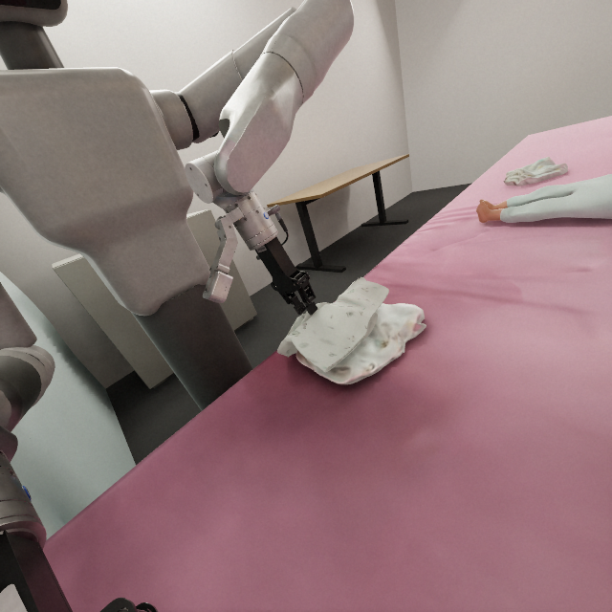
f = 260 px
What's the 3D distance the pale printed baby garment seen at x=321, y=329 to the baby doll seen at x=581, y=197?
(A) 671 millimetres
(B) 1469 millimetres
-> (A)
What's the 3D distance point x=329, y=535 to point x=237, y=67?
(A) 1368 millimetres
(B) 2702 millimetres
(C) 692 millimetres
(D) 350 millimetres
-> (C)
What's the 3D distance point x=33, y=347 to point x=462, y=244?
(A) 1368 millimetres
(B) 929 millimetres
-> (B)
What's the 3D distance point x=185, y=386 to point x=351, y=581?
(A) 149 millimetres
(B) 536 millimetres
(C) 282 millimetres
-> (B)
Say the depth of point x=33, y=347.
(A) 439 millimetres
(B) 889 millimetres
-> (A)
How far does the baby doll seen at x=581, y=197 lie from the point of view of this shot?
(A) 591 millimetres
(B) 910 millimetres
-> (A)
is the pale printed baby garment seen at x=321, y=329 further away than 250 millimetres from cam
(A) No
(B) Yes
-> (B)
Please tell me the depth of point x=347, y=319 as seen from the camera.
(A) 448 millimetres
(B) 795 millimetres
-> (A)
